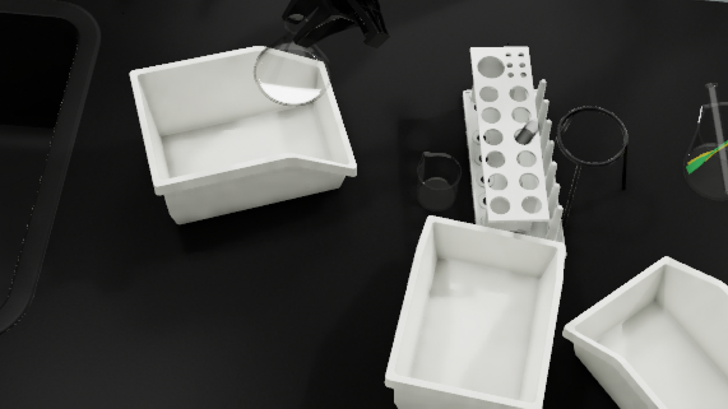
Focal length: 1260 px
**Question:** dist the white bin seen at (x=445, y=335) to the small clear glass beaker seen at (x=434, y=167)?
a. 0.2 m
b. 0.7 m
c. 1.2 m
d. 0.4 m
**Answer:** a

**Question:** Test: the small clear glass beaker seen at (x=434, y=167) width greater than 0.06 m?
a. Yes
b. No
**Answer:** b

